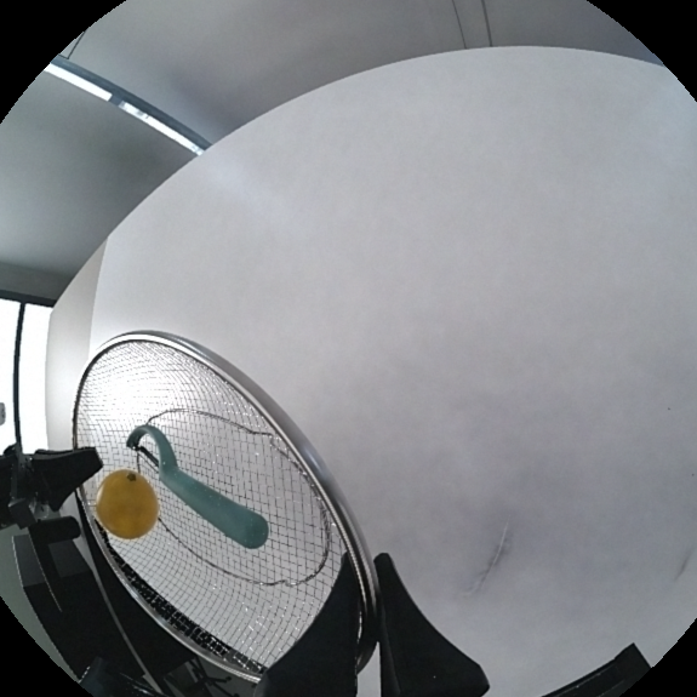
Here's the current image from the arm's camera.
Prompt: Estimate the true distance between pixel (496, 178) and the yellow lemon at (130, 490). I need it in cm. Just the number.
Response: 36.0

Prompt: Estimate the true distance between the teal green peeler at (223, 510) and the silver wire mesh basket at (347, 525). I need it in cm. Just the number.
Response: 10.8

Prompt: Estimate the true distance between pixel (270, 617) and pixel (617, 204). I need it in cm. Just the number.
Response: 49.1

Prompt: Estimate the true distance between pixel (360, 390) and pixel (141, 196). I need it in cm. Just the number.
Response: 132.1

Prompt: Estimate the true distance between pixel (287, 573) and pixel (249, 229). I need it in cm. Just the number.
Response: 33.4

Prompt: Need depth of the teal green peeler at (223, 510) from the camera. I need it in cm. Just the number.
Response: 14.2

